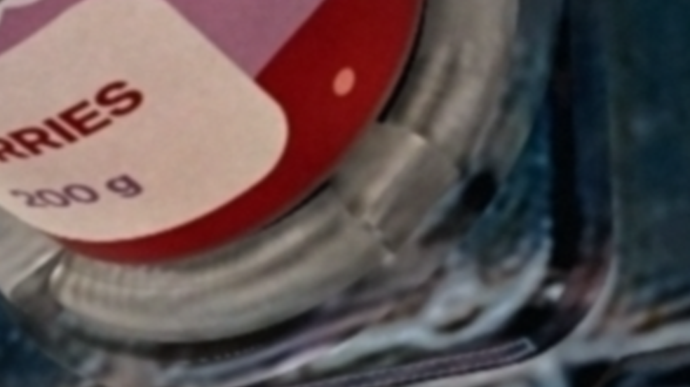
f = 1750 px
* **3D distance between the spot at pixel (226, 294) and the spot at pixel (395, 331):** 2.1 centimetres
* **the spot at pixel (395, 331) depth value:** 20.5 centimetres
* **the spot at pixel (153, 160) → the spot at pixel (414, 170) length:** 3.0 centimetres
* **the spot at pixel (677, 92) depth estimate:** 19.7 centimetres
